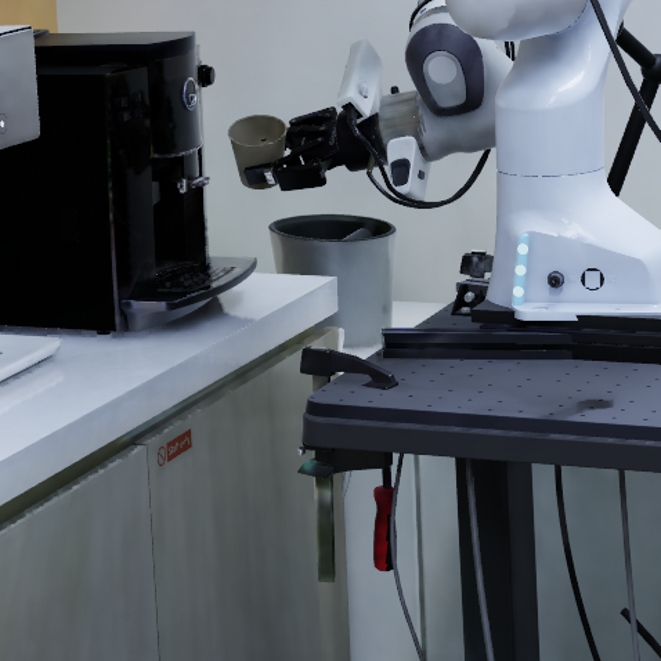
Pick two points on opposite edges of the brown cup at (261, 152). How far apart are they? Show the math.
Real size ≈ 6.0 cm
Edge pixels: (234, 152), (284, 152)
Size in the image = 284 − 234 = 50 px
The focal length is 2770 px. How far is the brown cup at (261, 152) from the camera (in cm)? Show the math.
Distance = focal length × real size / size in the image = 2770 × 6.0 / 50 = 332.4 cm
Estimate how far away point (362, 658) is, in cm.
373.1
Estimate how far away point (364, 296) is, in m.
3.75
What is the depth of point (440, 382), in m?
2.73
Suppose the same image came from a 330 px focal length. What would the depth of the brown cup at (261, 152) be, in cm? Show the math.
Distance = focal length × real size / size in the image = 330 × 6.0 / 50 = 39.6 cm
